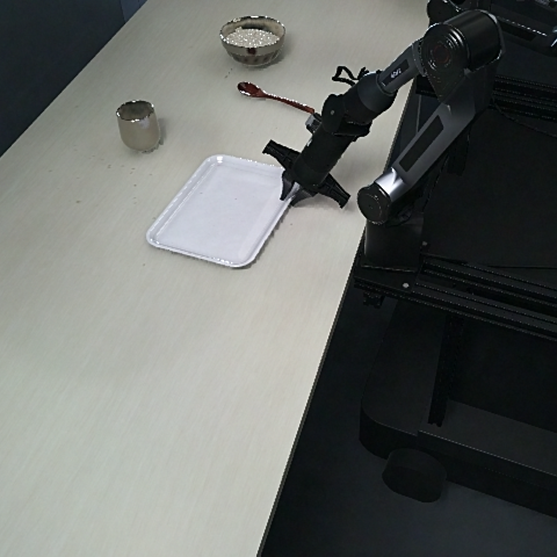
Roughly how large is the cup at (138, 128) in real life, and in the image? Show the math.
Physical span: about 9.7 cm
Edges: (133, 101), (143, 150)
Span in the image = sqrt((143 - 133)^2 + (150 - 101)^2) = 50 px
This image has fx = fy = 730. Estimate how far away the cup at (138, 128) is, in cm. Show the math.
Distance from the camera = focal length * physical span / span in the image = 730 * 9.7 / 50 = 141.6 cm
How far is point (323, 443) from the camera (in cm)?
179.3
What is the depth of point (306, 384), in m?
1.018
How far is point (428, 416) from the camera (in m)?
1.537
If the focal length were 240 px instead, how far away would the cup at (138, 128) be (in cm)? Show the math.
Distance from the camera = focal length * physical span / span in the image = 240 * 9.7 / 50 = 46.6 cm
